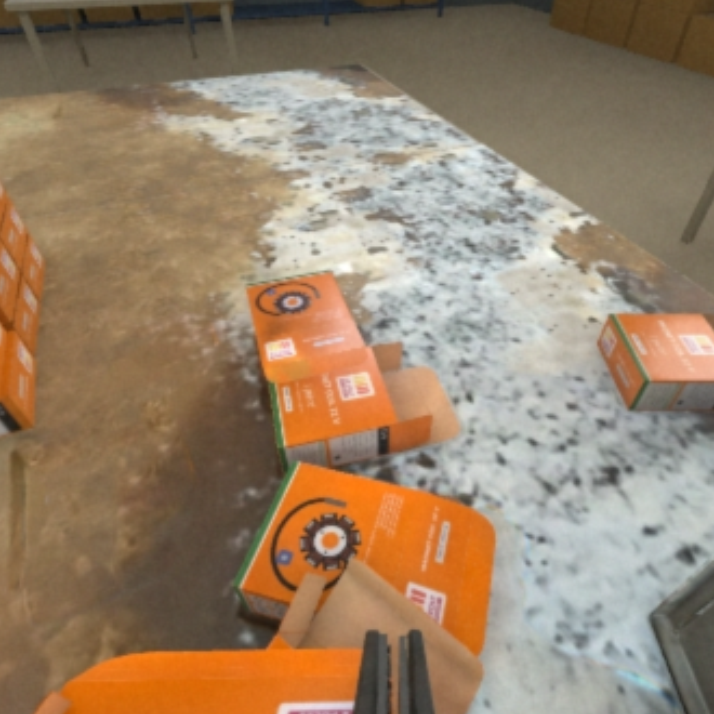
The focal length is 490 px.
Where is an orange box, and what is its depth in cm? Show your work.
Pixel: (306, 332)
Edge pixels: (255, 335), (350, 315)
Span in pixels = √((350 − 255)² + (335 − 315)²) = 97 px
Physical span ≈ 10.3 cm
Depth = focal length × physical span / span in pixels = 490 × 10.3 / 97 = 52.0 cm
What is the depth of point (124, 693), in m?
0.152
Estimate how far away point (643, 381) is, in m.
0.476
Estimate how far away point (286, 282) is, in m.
0.581
